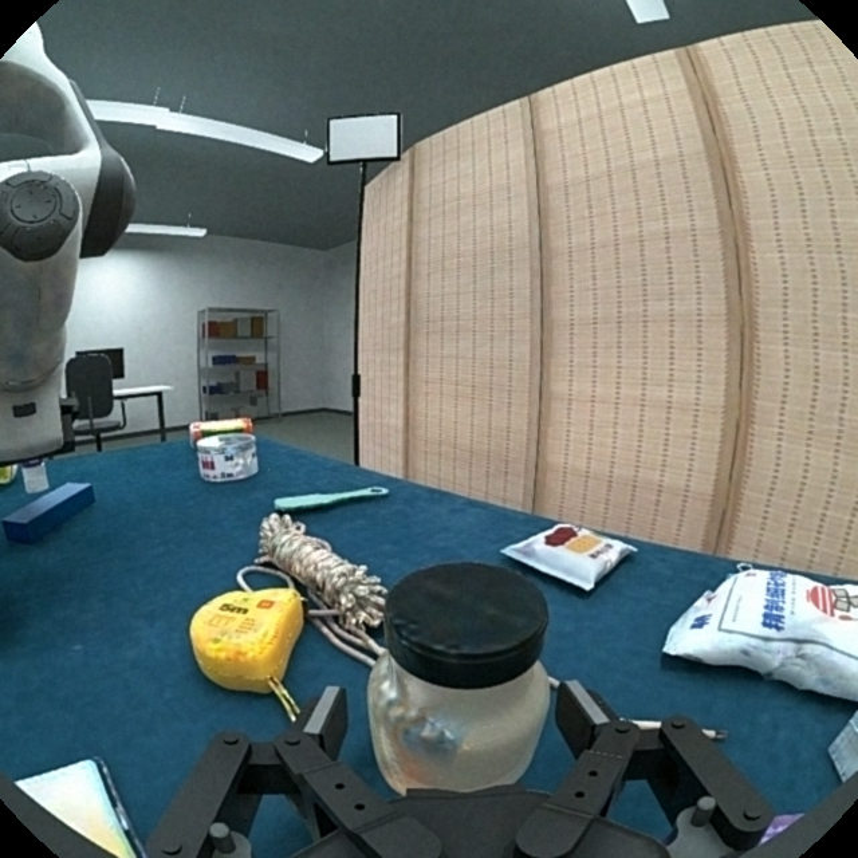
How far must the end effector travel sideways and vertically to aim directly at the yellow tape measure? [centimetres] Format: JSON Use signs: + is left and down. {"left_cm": 12.3, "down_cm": -0.5}
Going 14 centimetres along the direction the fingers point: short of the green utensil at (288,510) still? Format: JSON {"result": true}
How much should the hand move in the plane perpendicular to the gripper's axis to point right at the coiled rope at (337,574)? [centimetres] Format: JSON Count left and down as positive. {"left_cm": 7.5, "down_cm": -2.7}
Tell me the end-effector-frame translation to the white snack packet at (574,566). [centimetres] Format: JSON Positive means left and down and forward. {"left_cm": -11.3, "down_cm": -2.1, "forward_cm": 16.6}
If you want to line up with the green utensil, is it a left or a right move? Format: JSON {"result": "left"}
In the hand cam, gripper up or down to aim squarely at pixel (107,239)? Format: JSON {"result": "up"}
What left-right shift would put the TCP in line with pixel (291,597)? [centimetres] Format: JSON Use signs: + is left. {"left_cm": 10.0}
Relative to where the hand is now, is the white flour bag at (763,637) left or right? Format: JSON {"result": "right"}
